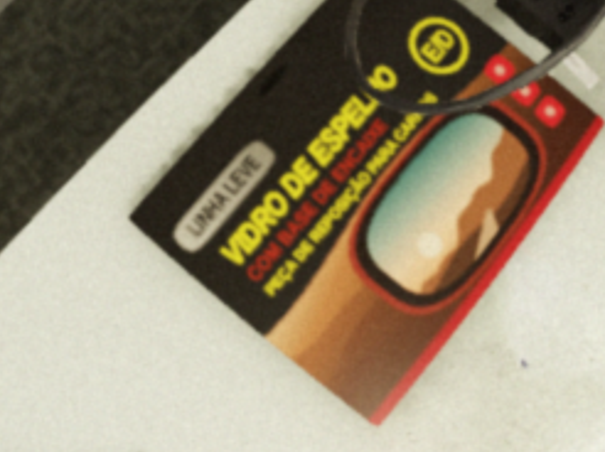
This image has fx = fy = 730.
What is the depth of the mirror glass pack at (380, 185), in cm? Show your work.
Real size ≈ 18.9 cm
Endpoints: (249, 81), (495, 277)
Size in the image = sqrt((495 - 249)^2 + (277 - 81)^2) = 315 px
Depth = focal length * real size / size in the image = 730 * 18.9 / 315 = 43.8 cm
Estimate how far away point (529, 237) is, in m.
0.452
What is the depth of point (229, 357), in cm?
41.8
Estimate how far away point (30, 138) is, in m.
1.619
